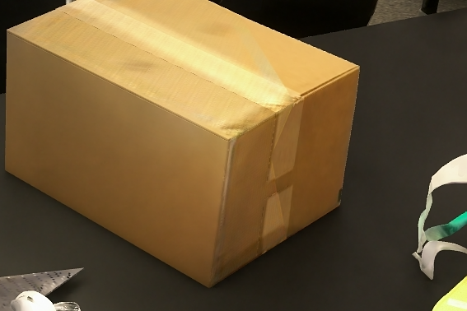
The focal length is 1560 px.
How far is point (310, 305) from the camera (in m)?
2.310
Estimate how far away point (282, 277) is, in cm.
236.5
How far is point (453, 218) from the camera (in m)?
2.564
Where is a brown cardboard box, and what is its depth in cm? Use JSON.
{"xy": [159, 126], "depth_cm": 226.6}
